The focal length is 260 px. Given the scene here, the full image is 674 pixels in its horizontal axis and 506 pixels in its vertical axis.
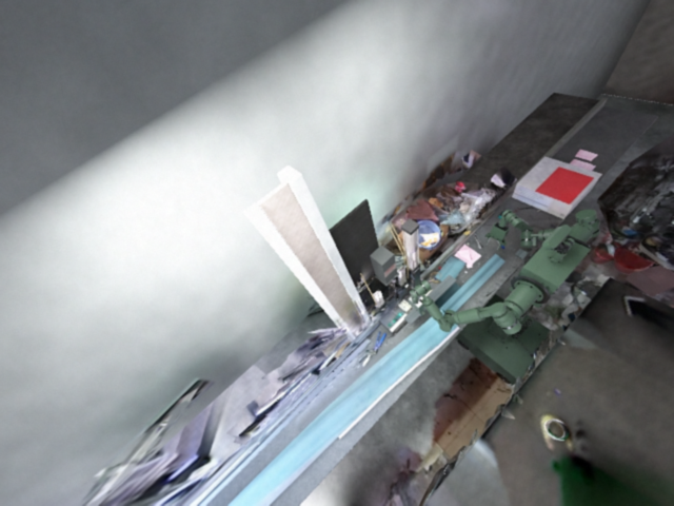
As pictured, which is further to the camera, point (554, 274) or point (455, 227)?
point (455, 227)

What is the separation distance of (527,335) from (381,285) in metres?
1.48

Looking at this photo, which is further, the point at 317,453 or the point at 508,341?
the point at 508,341

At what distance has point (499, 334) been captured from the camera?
89.50 inches

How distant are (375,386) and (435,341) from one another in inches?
20.24

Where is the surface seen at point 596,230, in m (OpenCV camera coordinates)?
(1.515, -0.132, 1.513)

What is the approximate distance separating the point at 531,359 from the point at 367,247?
1867 millimetres

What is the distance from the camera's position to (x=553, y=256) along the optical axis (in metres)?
1.36

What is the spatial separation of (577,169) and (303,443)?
9.550ft

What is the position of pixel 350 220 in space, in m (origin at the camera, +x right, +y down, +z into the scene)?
(0.063, -0.153, 1.232)

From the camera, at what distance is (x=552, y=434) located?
1.33 metres

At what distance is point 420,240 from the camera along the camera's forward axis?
6.613 feet

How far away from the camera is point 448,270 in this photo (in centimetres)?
206.4

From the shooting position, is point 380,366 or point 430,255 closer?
point 380,366

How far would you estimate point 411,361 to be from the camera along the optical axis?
5.788 ft

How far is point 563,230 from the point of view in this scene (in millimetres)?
1283

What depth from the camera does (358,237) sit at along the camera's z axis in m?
1.35
